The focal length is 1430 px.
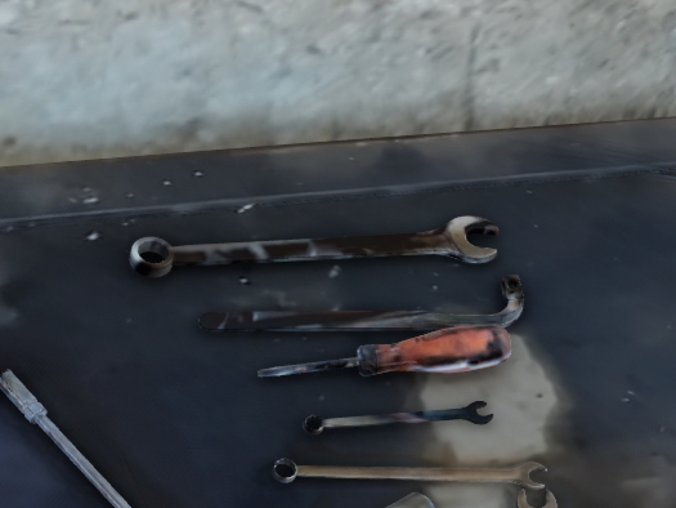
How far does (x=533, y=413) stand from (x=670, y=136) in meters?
0.32

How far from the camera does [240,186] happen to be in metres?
1.09

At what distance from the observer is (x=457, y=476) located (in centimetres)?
92.8

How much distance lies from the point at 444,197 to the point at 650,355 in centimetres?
20.5

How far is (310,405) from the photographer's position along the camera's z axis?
0.96 m

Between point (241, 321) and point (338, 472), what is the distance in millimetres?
140

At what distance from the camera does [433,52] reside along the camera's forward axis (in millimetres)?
1157

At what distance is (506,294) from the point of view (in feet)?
3.38

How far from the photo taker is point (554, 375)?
0.99 meters

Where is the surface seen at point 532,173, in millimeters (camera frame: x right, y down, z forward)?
(154, -63, 1124)

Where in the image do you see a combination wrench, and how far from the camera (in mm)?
[330, 248], 1052 mm

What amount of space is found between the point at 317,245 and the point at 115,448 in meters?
0.22

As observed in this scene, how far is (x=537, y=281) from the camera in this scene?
41.47 inches

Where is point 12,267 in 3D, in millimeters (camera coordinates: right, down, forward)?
(-231, 9, 1036)

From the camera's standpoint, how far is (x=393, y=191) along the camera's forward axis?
1100 millimetres
